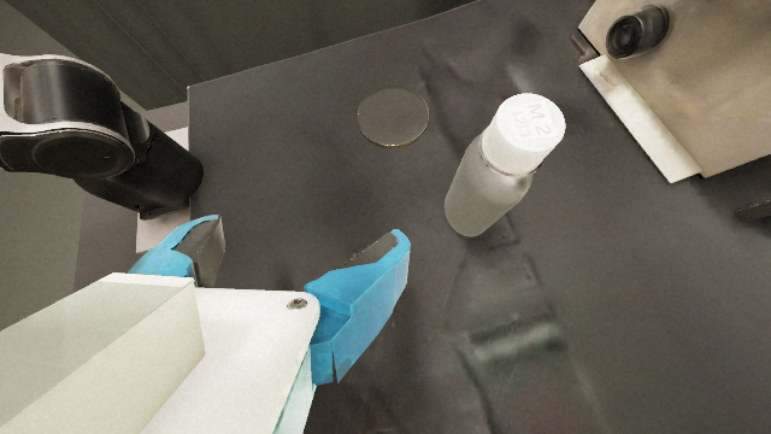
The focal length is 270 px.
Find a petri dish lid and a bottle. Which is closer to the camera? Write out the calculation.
Petri dish lid: at (386, 116), depth ≈ 34.3 cm
Bottle: at (481, 192), depth ≈ 19.9 cm
Depths: 19.9 < 34.3
Closer to the camera: bottle
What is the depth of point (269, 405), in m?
0.063
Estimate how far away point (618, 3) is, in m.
0.317
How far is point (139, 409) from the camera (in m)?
0.055
